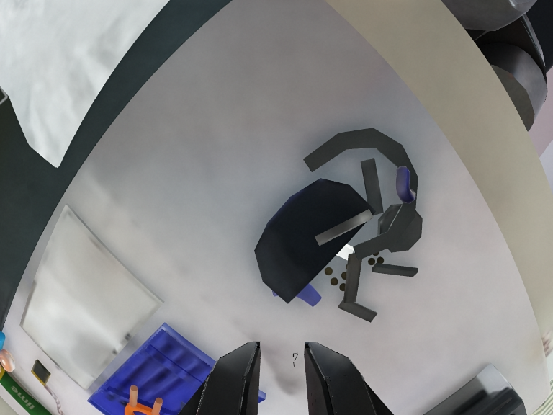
Checking: how far is the thin grey strip located at (330, 233) from my camera right now? I need it in cm. Number only.
Answer:
10
depth of the flat whitish tray located at (108, 300)
I need it in cm. Number only.
Answer:
13
What is the Euclidean distance between the small curved hook located at (401, 189) and the flat whitish tray located at (108, 300)? I need it in cm. Number only.
Answer:
15
Tell me the distance from the viewpoint to the small curved hook located at (401, 189). I need it in cm. Number only.
Answer:
10
